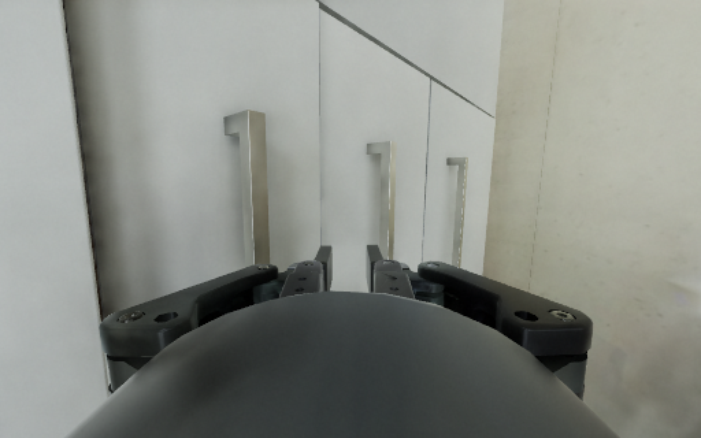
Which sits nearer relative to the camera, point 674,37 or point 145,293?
point 145,293

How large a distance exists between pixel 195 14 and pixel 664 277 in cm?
87.6

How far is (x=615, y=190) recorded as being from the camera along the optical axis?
0.598m

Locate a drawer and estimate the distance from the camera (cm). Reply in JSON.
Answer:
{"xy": [452, 125], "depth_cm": 47.3}

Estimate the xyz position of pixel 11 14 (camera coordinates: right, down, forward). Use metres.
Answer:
(-0.126, -0.076, 0.101)

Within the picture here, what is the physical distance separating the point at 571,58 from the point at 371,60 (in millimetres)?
616

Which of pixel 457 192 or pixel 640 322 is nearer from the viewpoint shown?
pixel 457 192

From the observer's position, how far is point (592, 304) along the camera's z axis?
0.642 metres

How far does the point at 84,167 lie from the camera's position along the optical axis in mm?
135

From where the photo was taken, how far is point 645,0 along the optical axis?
544mm

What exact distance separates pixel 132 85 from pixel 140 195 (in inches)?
2.30

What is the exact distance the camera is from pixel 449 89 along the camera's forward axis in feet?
1.504

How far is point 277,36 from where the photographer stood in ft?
0.676

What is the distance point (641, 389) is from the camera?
60.1 cm

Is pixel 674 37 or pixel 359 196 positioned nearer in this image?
pixel 359 196

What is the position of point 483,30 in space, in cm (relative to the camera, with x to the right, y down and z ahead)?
(26.5, -37.4, 54.2)

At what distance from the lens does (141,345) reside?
0.069 meters

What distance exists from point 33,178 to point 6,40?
2.00 inches
